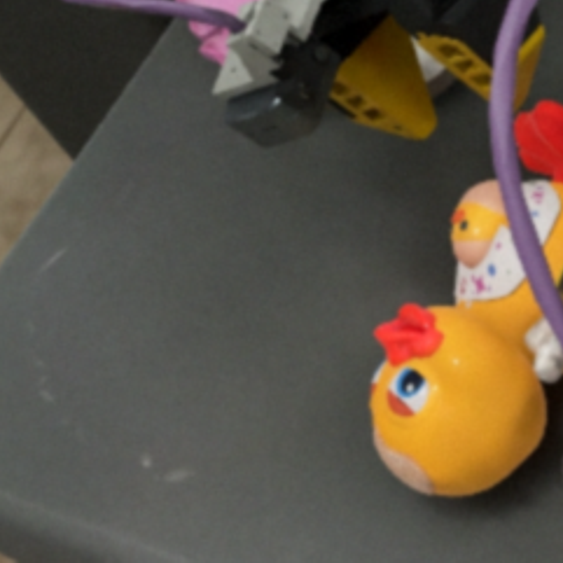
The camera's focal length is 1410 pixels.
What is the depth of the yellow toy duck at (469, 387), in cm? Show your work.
True span ~ 8.0 cm
Opposite edges: (452, 306), (490, 485)
Span in pixels = sqrt((490 - 452)**2 + (485 - 306)**2) = 183 px
Distance from the camera = focal length * true span / span in pixels = 1410 * 8.0 / 183 = 61.6 cm
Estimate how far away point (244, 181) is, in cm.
81.6
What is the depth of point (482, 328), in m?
0.629
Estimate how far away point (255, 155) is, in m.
0.825
